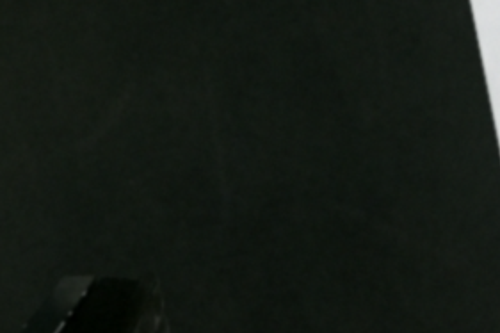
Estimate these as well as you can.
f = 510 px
Along the gripper's pointing direction, how far is the fingertip plane from the surface at 351,207? Tell me briefly.
Something like 6.5 cm.

